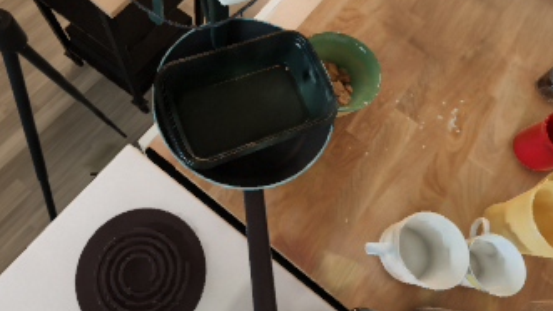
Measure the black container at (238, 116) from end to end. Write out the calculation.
Actual size ≈ 22.3 cm
Endpoints: (163, 124), (323, 66)
Apparent size = √((323 - 163)² + (124 - 66)²) = 170 px
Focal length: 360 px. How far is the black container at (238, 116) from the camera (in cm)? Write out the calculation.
Distance = focal length × actual size / apparent size = 360 × 22.3 / 170 = 47.2 cm
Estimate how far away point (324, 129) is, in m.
0.479
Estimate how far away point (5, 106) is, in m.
1.562
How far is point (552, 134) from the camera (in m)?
0.650
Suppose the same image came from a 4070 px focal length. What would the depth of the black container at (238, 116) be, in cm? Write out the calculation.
Distance = focal length × actual size / apparent size = 4070 × 22.3 / 170 = 533.9 cm
